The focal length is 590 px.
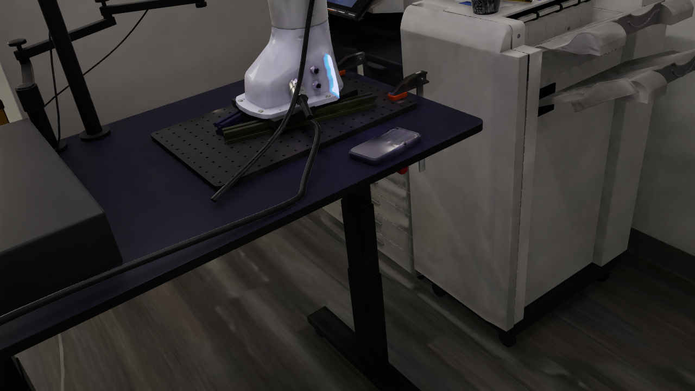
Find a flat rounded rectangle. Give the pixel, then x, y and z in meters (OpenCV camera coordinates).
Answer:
(392,142), at (0.079, -0.094, 1.047)

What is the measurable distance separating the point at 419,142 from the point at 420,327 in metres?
1.02

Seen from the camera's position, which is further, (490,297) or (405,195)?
(405,195)

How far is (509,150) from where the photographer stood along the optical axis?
1.42m

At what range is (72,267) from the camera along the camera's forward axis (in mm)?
795

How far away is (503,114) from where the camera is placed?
54.49 inches

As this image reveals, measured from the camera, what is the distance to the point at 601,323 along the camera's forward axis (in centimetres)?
186.9

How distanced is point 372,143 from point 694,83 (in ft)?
4.05

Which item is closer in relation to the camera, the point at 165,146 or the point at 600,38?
the point at 165,146

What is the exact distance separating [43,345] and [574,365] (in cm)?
173.3

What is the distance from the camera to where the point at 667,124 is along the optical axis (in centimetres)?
187.1

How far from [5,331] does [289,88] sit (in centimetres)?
61.5

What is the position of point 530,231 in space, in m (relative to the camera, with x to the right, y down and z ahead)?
(0.507, 0.100, 1.635)

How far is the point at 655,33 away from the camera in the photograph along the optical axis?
1.55 m

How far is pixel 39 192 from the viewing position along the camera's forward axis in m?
0.86

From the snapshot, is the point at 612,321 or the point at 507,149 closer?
the point at 507,149

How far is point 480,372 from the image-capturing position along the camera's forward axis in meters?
1.75

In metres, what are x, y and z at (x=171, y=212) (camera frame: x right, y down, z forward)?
(-0.281, 0.027, 0.946)
